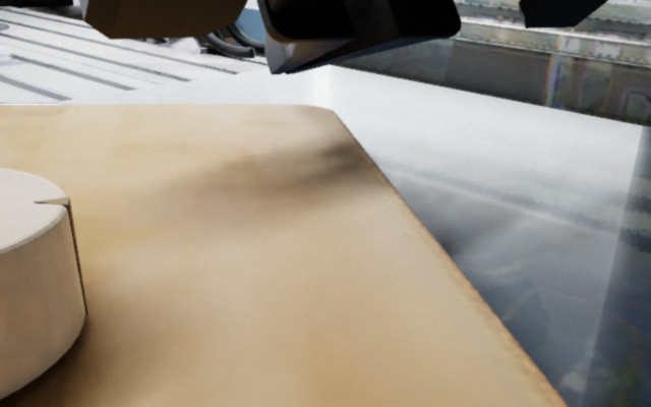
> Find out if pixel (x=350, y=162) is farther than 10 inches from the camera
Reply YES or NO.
NO
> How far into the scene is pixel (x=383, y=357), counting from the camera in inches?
4.4
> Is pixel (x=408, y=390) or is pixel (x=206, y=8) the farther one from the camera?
pixel (x=206, y=8)
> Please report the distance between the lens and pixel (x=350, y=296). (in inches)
5.1
